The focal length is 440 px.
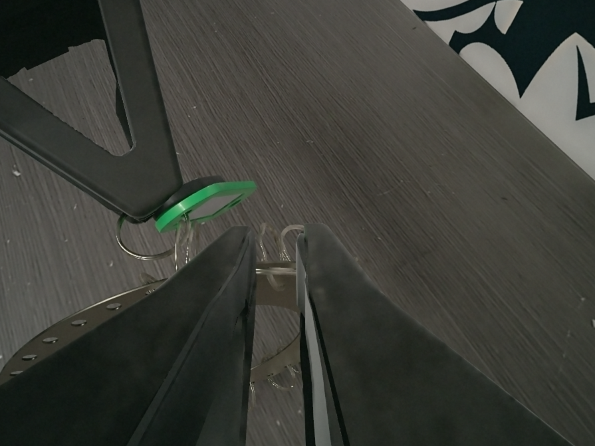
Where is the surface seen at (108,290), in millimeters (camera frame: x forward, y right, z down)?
(299, -130, 46)

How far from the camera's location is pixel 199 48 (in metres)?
0.455

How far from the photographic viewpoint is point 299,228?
158 mm

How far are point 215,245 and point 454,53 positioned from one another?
498 mm

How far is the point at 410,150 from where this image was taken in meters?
0.394

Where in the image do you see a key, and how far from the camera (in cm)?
(205, 207), 13.0 cm

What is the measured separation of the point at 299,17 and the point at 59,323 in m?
0.465

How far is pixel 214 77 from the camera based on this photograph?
1.414 ft

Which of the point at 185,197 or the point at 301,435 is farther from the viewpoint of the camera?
the point at 301,435

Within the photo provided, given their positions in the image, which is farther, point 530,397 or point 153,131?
point 530,397

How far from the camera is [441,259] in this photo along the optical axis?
1.088ft

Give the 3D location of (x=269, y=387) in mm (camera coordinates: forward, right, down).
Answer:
(271, -17, 102)

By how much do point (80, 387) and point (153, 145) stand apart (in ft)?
0.282

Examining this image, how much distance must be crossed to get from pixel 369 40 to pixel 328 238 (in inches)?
18.45

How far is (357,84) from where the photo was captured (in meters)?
0.440

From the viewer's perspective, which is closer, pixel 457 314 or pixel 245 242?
pixel 245 242

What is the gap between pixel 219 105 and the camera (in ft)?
1.343

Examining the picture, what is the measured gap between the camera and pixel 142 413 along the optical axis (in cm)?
3.1
